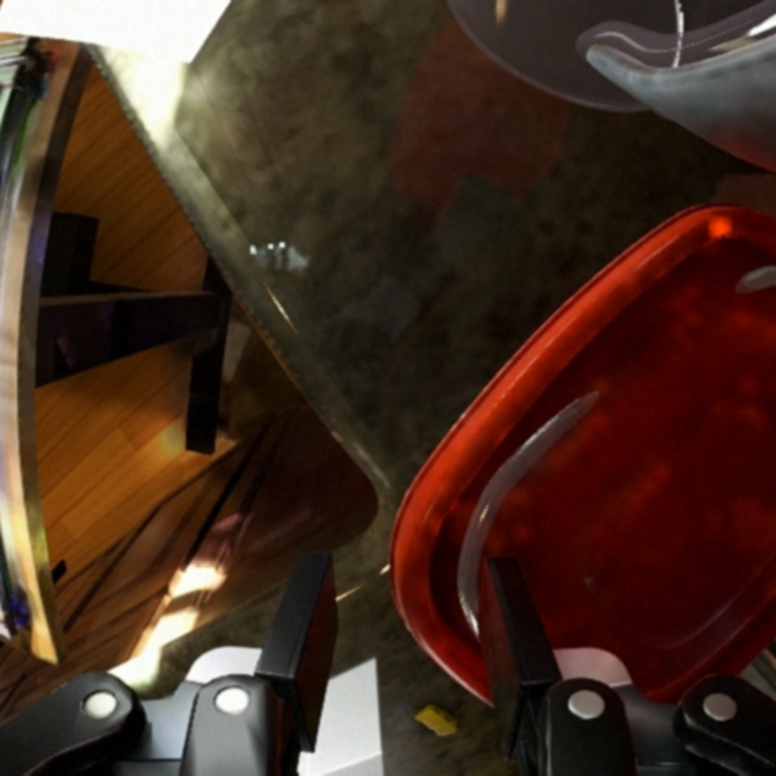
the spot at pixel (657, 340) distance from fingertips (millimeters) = 79
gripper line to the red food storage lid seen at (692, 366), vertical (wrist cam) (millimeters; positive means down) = -48
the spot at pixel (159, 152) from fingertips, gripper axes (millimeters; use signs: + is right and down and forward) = -105, -126, +92
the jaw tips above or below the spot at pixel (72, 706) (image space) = above
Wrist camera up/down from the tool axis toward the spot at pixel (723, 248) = up
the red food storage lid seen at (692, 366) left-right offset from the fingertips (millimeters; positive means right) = +67
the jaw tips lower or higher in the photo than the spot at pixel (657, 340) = lower
